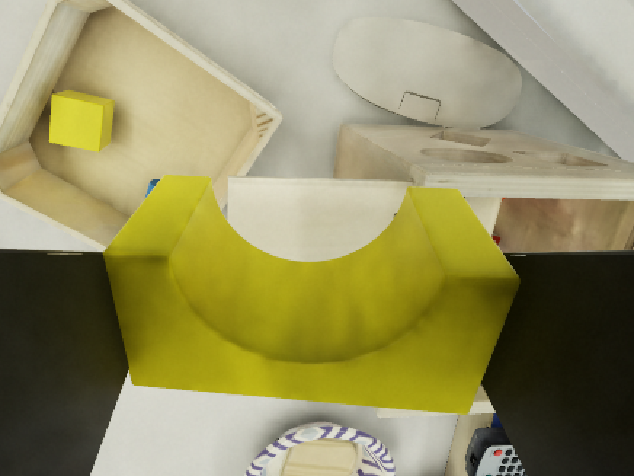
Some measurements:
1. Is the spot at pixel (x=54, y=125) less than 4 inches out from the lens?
no
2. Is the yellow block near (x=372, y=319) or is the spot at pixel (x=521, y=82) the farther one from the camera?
the spot at pixel (x=521, y=82)
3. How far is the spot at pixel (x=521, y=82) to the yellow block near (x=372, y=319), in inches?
12.5 inches
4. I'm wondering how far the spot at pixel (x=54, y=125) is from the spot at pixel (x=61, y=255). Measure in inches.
9.5 inches
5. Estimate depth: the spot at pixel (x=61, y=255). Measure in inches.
1.9 inches
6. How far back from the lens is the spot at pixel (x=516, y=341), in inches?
2.6 inches
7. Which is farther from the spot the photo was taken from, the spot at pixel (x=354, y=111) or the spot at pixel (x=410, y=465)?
the spot at pixel (x=410, y=465)
